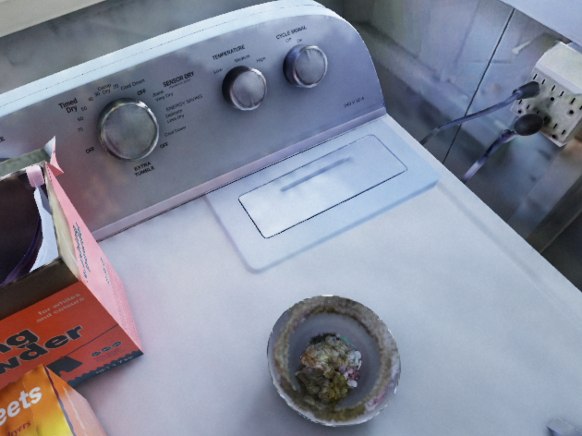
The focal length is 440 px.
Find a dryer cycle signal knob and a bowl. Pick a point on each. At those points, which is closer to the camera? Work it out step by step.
Dryer cycle signal knob: at (306, 63), depth ≈ 54.5 cm
Bowl: at (296, 337), depth ≈ 46.5 cm
Depths: 46.5 < 54.5
Closer to the camera: bowl
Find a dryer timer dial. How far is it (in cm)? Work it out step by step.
Position in the image: (138, 138)
Edge pixels: (110, 102), (145, 156)
Apparent size = √((145 - 110)² + (156 - 102)²) = 64 px
Physical size ≈ 7.2 cm
Distance = focal length · physical size / apparent size = 440 · 7.2 / 64 = 49.5 cm
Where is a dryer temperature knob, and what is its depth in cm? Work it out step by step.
Position in the image: (249, 89)
Edge pixels: (222, 81), (265, 95)
Apparent size = √((265 - 222)² + (95 - 81)²) = 45 px
Physical size ≈ 5.6 cm
Distance = focal length · physical size / apparent size = 440 · 5.6 / 45 = 54.8 cm
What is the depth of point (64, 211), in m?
0.365
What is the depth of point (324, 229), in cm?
55.2
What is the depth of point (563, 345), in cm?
45.4
